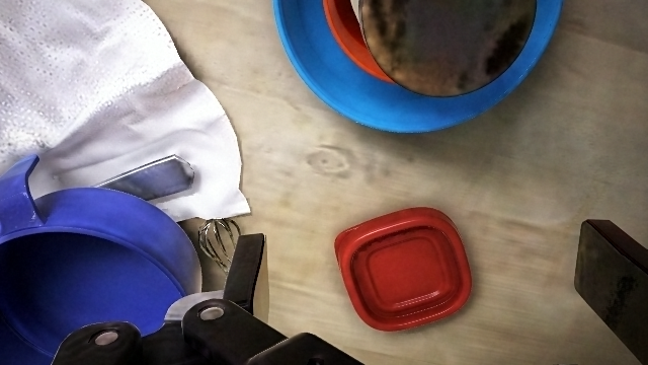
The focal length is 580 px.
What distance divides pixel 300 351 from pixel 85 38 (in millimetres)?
224

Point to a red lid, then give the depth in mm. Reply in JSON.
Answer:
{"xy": [408, 250], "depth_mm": 310}

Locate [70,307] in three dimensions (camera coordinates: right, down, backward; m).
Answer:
(-0.139, 0.069, -0.317)

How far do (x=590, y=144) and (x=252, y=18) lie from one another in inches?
7.15

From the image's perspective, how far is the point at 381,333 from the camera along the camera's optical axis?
1.103ft

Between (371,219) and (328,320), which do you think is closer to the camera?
(371,219)

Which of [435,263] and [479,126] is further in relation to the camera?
[435,263]

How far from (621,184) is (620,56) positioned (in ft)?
0.22

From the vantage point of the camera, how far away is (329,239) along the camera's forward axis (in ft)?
1.03

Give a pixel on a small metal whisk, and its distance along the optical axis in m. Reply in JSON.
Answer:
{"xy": [208, 225], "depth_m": 0.300}

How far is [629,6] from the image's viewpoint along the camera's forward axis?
0.27 meters

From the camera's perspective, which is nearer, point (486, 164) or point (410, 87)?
point (410, 87)

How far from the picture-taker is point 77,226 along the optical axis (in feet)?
0.80

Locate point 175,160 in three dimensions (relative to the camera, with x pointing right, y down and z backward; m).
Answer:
(-0.073, -0.011, -0.284)

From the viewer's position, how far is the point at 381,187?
0.30 metres

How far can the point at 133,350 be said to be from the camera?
101 millimetres

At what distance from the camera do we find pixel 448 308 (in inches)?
12.50

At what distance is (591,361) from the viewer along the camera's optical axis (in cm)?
34.6

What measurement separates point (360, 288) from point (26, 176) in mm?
174
